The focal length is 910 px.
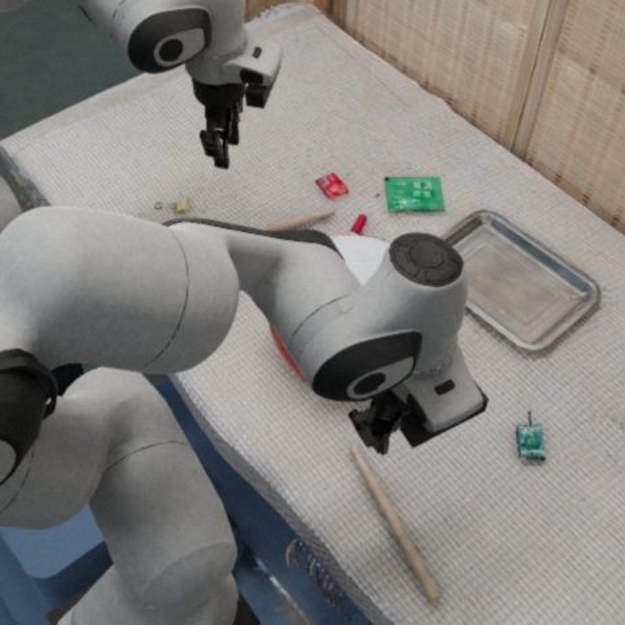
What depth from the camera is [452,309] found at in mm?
836

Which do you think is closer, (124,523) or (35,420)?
(35,420)

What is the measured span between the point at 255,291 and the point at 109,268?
0.301 meters

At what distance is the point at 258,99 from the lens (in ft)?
3.940

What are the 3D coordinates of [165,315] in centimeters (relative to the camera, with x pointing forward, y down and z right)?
(61.6, 0.2, -10.0)

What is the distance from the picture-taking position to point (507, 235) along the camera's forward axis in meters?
1.515

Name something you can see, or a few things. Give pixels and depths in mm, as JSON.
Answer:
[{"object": "wooden drumstick", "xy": [399, 530], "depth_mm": 1191}, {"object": "silver metal tray", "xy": [523, 301], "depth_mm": 1439}, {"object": "green packet", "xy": [424, 188], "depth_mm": 1584}]

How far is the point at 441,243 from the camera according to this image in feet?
2.758

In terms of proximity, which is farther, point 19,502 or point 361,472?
point 361,472

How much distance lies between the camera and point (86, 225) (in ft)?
1.914

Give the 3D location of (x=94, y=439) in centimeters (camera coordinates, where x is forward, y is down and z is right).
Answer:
(74.9, 10.4, -18.0)

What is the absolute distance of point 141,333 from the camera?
0.609 metres

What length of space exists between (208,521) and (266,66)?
636mm

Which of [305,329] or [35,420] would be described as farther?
[305,329]

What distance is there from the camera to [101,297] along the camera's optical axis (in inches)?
22.76

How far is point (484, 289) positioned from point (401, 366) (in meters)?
0.649

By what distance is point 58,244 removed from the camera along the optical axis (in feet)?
1.855

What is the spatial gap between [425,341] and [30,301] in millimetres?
410
